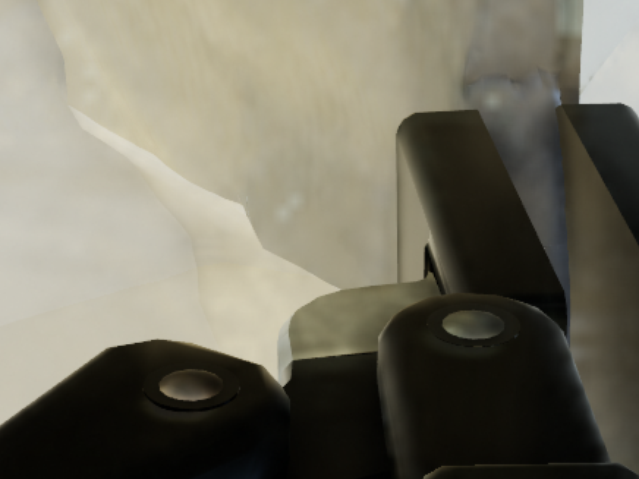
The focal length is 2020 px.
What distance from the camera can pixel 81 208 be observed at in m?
0.321

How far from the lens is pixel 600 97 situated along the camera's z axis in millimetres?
378

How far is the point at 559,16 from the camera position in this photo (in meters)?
0.172

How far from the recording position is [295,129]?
0.228 m

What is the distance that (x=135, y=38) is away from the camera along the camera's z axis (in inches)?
9.91

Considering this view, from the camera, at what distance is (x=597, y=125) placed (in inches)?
6.42

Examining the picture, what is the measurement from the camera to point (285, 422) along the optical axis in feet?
0.393

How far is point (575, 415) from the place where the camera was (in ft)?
0.385

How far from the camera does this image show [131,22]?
0.251 m
